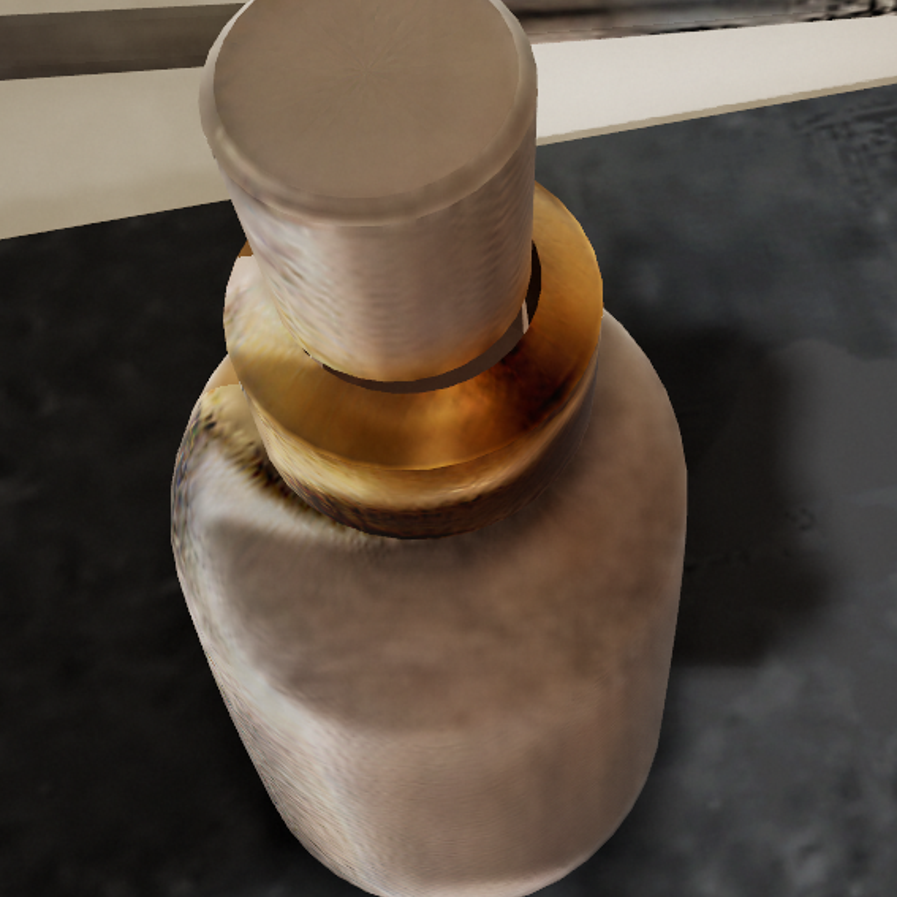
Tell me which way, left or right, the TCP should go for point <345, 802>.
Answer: Relative to the gripper, point <345, 802> is on the left.
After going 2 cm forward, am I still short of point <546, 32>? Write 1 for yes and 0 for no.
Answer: 1
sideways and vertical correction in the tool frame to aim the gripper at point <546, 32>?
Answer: The sideways and vertical offset from the gripper's axis to point <546, 32> is 0.003 m right and 0.047 m up.
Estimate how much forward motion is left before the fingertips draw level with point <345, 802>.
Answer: The gripper's remaining advance to be level with point <345, 802> is 0.015 m.
